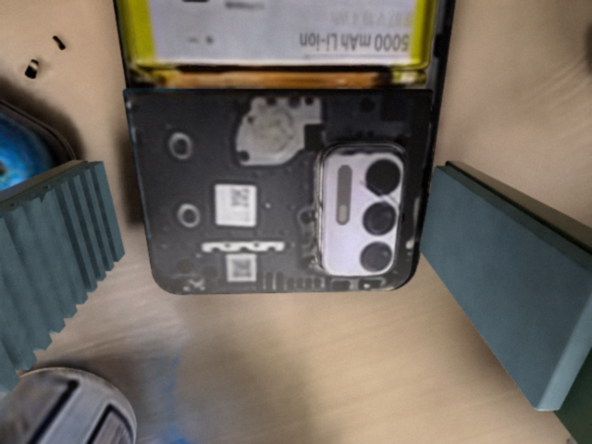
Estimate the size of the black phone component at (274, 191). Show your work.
Physical size ≈ 6.8 cm
Edge pixels: (138, 191), (420, 191)
Apparent size = 420 - 138 = 282 px
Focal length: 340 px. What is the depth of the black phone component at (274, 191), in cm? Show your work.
Depth = focal length * physical size / apparent size = 340 * 6.8 / 282 = 8.2 cm
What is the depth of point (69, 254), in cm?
6.4
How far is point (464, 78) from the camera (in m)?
0.08
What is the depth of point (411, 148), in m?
0.08
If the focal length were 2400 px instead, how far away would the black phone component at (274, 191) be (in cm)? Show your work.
Depth = focal length * physical size / apparent size = 2400 * 6.8 / 282 = 57.9 cm
